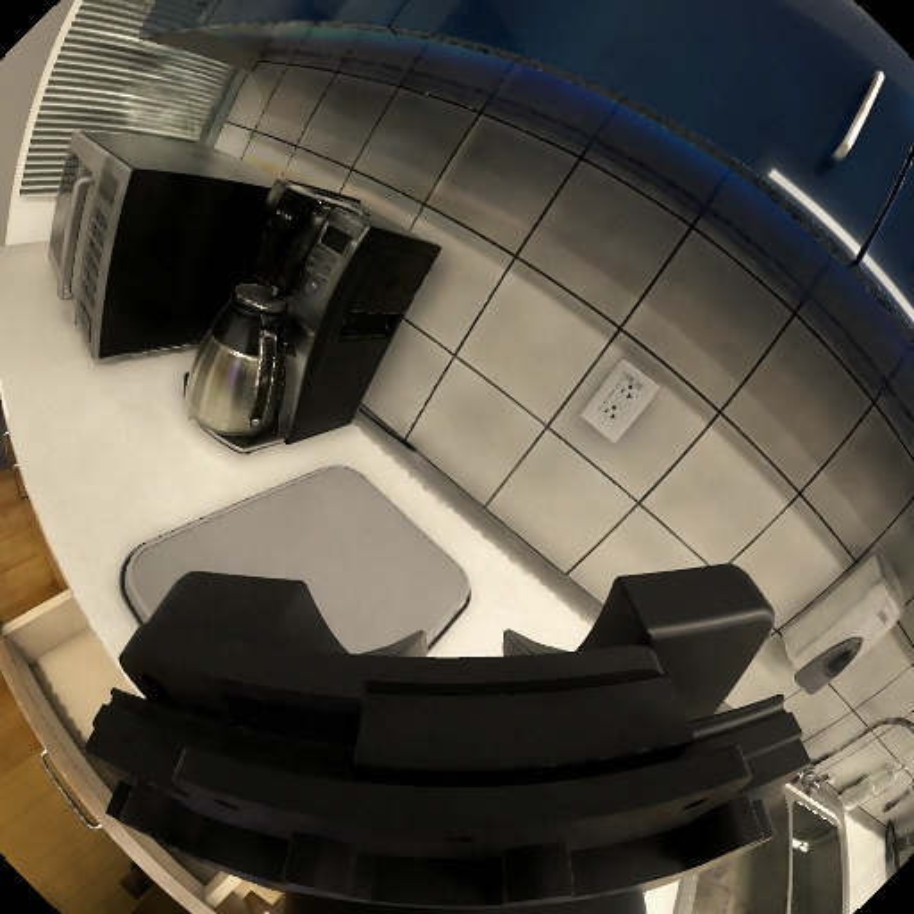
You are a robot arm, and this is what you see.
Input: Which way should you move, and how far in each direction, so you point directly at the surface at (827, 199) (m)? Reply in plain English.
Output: Jog 0.24 meters to the right and 0.21 meters up.
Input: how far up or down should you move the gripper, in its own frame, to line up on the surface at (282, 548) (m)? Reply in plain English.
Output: The up/down move of the end effector in its own frame that lines it up with the surface at (282, 548) is 0.17 meters down.
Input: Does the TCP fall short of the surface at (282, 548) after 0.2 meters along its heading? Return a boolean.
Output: True
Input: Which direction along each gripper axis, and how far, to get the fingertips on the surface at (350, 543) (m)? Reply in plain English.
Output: In the end effector's own frame, reaching the surface at (350, 543) takes a move of 0.14 meters to the left, 0.20 meters down and 0.32 meters forward.
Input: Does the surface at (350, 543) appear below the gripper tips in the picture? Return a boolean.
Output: False.
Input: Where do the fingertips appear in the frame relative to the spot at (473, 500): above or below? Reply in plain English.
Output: In the frame, the fingertips are below the spot at (473, 500).
